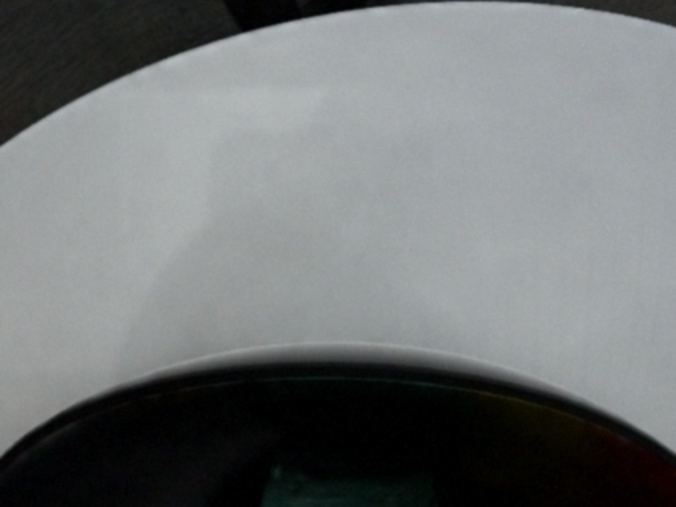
1. Estimate the extra distance from the camera to the spot at (556, 487) compared with the spot at (39, 455). (Unit: meters) Tell me briefly.
Something like 0.035 meters.
2. In this image, which is closer: the spot at (347, 405) or the spot at (35, 487)? Tell me briefly.
It looks like the spot at (35, 487) is nearer.
3. How distant is the spot at (528, 443) from the spot at (39, 455), in meters? Tell me briefly.
That's roughly 0.103 meters.
4. Now find how far the spot at (556, 487) is from the spot at (571, 487). (Unit: meters) Tell me briefly.
It comes to 0.005 meters.
5. Is the spot at (528, 443) nearer the camera than the spot at (624, 447), or is it the reverse? Tell me briefly.
The spot at (624, 447) is in front.
6. how about the spot at (571, 487), is it farther than 0.05 meters from the camera
yep
7. How far is the spot at (624, 447) from the spot at (35, 487), in meters? Tell me briefly.
~0.114 meters
